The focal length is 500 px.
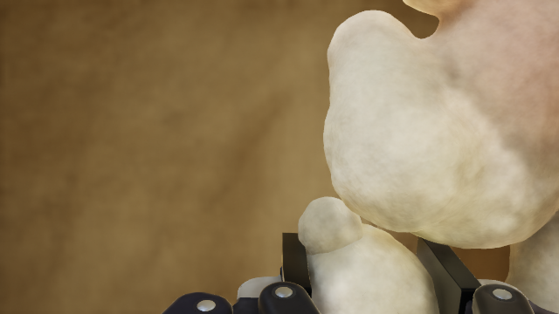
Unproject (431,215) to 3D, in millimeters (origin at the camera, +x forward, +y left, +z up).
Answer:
(120, -37, -14)

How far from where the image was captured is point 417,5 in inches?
5.75

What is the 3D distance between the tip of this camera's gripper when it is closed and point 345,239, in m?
0.025

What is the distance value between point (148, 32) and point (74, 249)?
0.118 meters

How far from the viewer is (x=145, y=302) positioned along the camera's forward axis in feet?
0.785

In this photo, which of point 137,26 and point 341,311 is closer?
point 341,311

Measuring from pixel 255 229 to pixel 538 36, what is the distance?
0.148 meters

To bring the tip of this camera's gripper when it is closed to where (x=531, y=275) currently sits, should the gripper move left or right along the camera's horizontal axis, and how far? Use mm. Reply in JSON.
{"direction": "right", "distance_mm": 53}

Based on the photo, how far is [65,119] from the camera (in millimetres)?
261

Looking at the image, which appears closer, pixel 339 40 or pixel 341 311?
pixel 341 311

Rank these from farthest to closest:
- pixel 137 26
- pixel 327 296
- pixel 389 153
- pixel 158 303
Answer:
pixel 137 26 > pixel 158 303 > pixel 327 296 > pixel 389 153

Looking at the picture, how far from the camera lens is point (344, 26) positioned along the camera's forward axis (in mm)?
160

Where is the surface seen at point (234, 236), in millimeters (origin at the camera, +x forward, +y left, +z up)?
(237, 22, -38)

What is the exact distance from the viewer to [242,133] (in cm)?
24.4

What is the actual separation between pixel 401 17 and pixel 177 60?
0.114 metres

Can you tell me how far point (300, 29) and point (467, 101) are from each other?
0.135 meters

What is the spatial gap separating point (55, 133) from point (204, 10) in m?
0.102

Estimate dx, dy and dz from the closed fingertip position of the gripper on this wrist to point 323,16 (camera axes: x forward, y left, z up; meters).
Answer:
(0.079, 0.004, 0.105)

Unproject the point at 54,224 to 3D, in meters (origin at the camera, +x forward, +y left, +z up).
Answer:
(0.253, 0.115, -0.035)

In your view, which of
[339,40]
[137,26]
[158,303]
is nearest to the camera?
[339,40]

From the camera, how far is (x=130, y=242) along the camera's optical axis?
0.804ft

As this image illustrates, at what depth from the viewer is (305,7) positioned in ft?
0.817

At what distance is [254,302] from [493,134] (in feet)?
0.245

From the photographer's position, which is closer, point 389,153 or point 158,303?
point 389,153

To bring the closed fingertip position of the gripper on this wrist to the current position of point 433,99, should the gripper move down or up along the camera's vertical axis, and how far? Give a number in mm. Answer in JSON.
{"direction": "up", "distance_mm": 49}

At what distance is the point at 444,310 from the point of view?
139 mm

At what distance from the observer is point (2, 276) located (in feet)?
0.832
